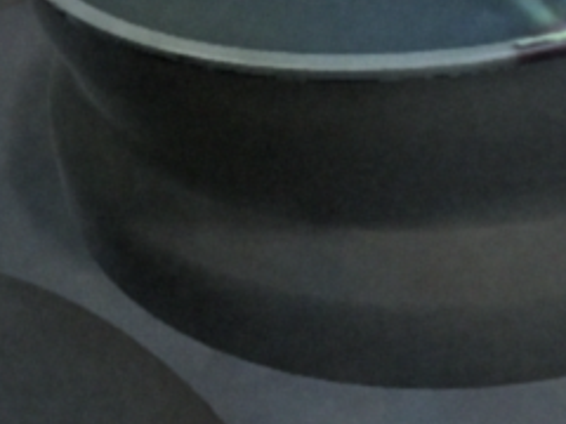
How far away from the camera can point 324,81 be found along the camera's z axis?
0.752 ft

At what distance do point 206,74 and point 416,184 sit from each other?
0.07m

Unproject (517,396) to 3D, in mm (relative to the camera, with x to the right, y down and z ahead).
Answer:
(77, 61, 270)

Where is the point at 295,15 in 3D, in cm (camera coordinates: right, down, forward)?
(0.4, -6.2, 25.5)

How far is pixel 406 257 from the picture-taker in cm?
26.0

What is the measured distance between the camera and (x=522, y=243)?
255 mm

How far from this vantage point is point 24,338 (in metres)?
0.27

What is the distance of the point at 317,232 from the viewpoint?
266 millimetres

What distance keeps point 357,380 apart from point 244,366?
0.143 feet

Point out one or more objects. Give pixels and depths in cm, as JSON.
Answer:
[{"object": "round grey metal container", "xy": [305, 224], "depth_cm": 26.7}]

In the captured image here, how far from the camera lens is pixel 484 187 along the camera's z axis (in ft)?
0.80

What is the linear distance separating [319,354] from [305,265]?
1.36 inches

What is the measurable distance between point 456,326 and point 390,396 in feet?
0.12

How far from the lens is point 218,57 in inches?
8.91

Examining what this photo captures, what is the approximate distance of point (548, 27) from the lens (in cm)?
22.3
